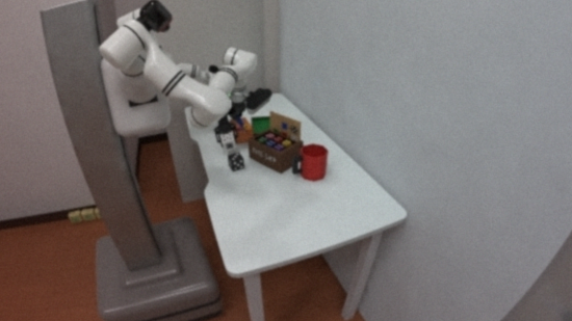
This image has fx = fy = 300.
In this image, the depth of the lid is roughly 113 centimetres.
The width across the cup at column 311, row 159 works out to 12 centimetres.
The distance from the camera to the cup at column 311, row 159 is 101 centimetres.
